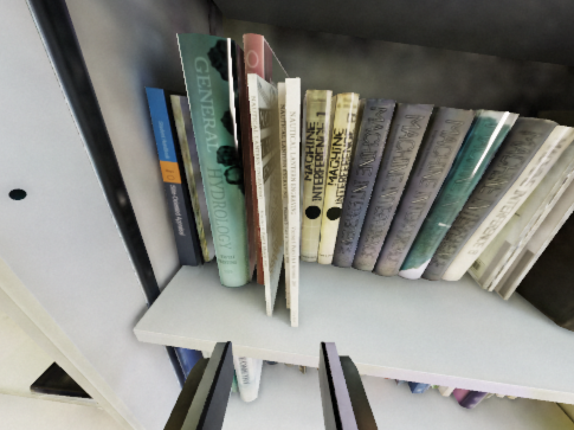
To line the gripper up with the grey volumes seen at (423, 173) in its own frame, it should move 0.18m to the right and 0.08m up.
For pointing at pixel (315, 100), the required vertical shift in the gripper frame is up.
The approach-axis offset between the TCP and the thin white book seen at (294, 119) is 0.05m.
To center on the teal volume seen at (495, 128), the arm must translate right.
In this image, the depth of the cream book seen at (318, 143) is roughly 0.22m.
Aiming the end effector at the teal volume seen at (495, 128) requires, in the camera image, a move up.
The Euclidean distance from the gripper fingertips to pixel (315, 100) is 0.22m.
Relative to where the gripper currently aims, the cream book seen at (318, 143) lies 0.04m to the right and 0.12m up.
